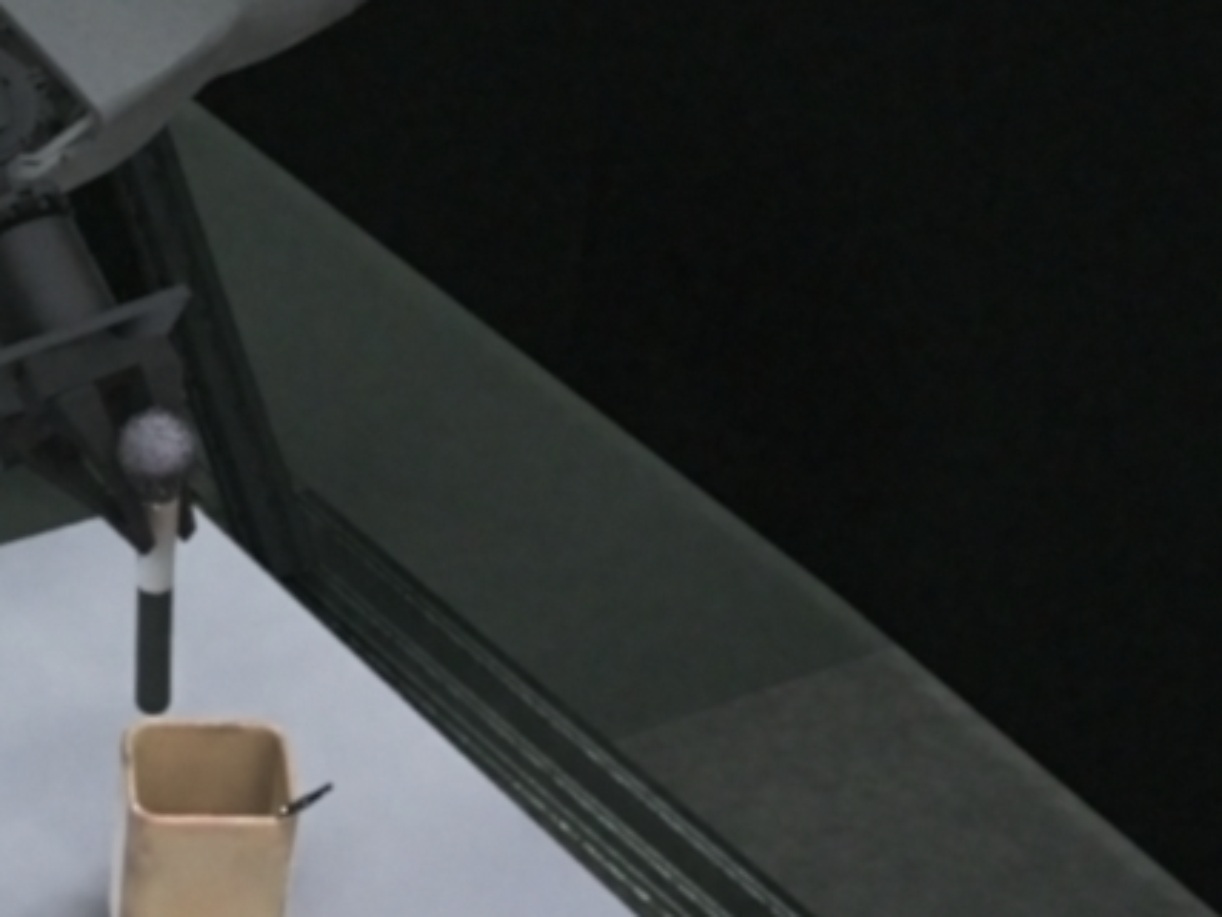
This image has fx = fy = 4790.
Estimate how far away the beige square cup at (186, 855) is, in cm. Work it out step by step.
True size ≈ 9.1 cm
Edge pixels: (111, 851), (293, 861)
Size in pixels = √((293 - 111)² + (861 - 851)²) = 182 px
Depth = focal length × true size / size in pixels = 4790 × 9.1 / 182 = 239.5 cm
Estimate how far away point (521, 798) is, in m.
3.573
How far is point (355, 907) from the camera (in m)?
2.348
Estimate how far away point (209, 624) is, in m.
2.533
